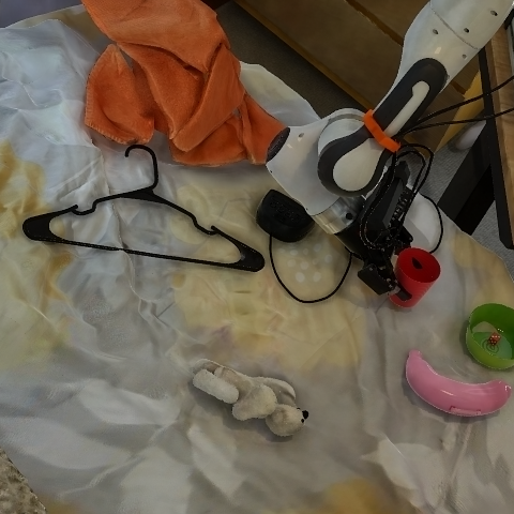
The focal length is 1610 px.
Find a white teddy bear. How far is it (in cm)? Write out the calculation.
Pixel: (262, 402)
Opposite edges: (193, 373), (307, 418)
Size in pixels = sqrt((307 - 193)**2 + (418 - 373)**2) = 123 px
Actual size ~ 19.0 cm
Depth = focal length * actual size / size in pixels = 1610 * 19.0 / 123 = 248.7 cm
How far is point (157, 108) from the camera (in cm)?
279.9
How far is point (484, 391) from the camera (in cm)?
263.6
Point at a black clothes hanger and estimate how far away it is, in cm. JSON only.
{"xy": [35, 231], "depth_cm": 257.7}
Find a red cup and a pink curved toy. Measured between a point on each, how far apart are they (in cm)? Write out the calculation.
Red cup: pixel (413, 281), depth ~ 267.5 cm
Pink curved toy: pixel (492, 397), depth ~ 263.6 cm
Offset across the image ~ 22.8 cm
Depth offset = 267.5 - 263.6 = 3.9 cm
Distance = sqrt(offset across the image**2 + depth offset**2) = sqrt(22.8**2 + 3.9**2) = 23.1 cm
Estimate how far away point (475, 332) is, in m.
2.799
